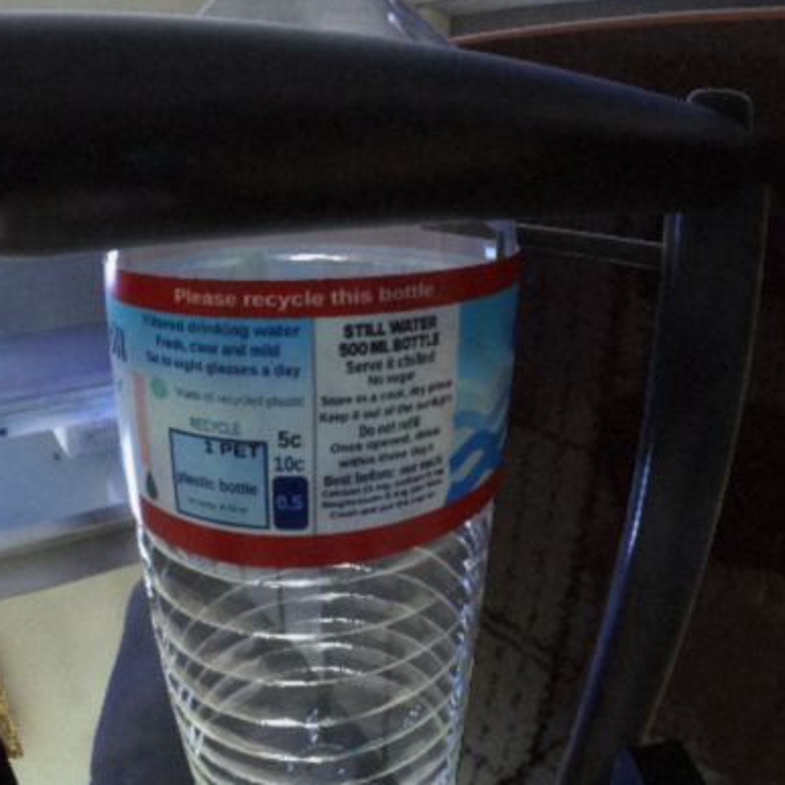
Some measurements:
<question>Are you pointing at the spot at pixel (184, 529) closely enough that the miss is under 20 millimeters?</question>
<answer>No.</answer>
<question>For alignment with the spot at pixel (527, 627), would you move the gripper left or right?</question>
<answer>right</answer>
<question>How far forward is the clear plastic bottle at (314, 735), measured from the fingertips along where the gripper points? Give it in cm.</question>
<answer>1.9</answer>
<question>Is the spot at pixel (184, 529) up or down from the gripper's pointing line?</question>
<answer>up</answer>
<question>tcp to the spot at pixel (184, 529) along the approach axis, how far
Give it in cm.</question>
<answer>1.8</answer>
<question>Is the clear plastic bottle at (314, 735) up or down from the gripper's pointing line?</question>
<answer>down</answer>
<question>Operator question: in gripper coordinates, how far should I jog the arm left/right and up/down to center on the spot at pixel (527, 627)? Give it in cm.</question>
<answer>right 9.8; down 13.5</answer>
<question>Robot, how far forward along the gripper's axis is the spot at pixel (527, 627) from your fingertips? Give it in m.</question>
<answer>0.226</answer>
